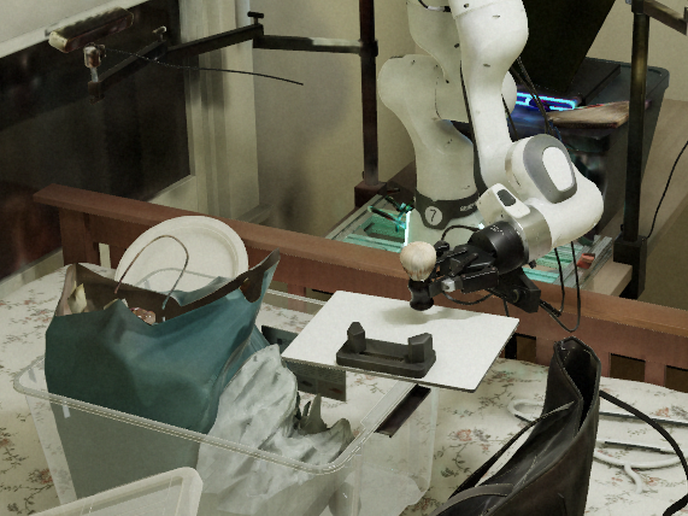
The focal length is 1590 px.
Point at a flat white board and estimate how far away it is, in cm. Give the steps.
Pixel: (447, 333)
Opposite edges: (306, 326), (498, 356)
Size in pixels = sqrt((498 - 306)**2 + (356 - 326)**2) = 194 px
Actual size ~ 30.1 cm
Depth = focal length * actual size / size in pixels = 1590 * 30.1 / 194 = 246.7 cm
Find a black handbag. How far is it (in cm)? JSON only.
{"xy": [552, 458], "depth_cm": 210.9}
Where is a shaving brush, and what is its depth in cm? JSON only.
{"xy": [415, 261], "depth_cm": 230.9}
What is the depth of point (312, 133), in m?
4.072
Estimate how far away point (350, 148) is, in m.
4.253
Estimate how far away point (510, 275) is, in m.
2.468
